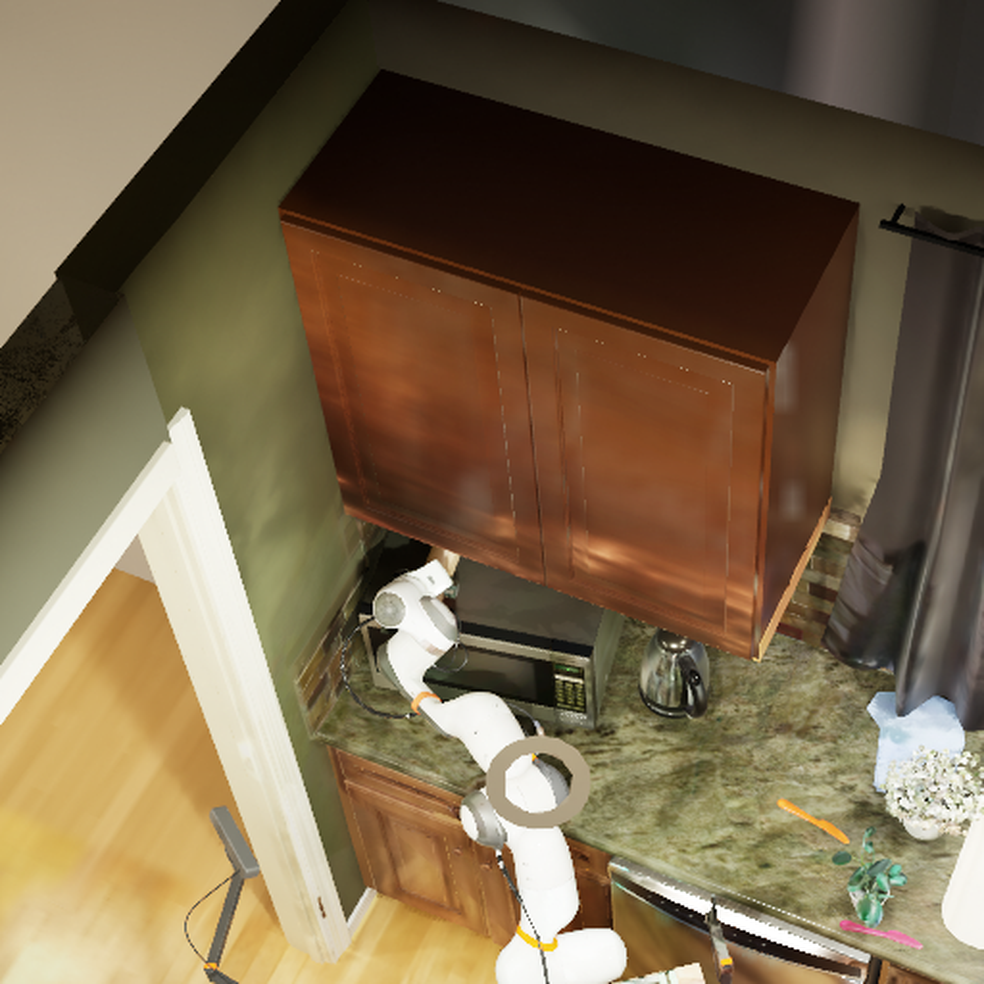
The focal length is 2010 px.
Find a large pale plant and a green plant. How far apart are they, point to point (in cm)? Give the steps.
Large pale plant: at (919, 804), depth ≈ 407.8 cm
Green plant: at (863, 883), depth ≈ 408.7 cm
Offset in the image plane ≈ 19.6 cm
Depth offset = 408.7 - 407.8 = 0.9 cm
Total distance = √(offset in the image plane² + depth offset²) = √(19.6² + 0.9²) = 19.6 cm
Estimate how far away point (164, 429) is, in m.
3.419
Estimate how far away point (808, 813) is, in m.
4.302
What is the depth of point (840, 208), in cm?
343.5
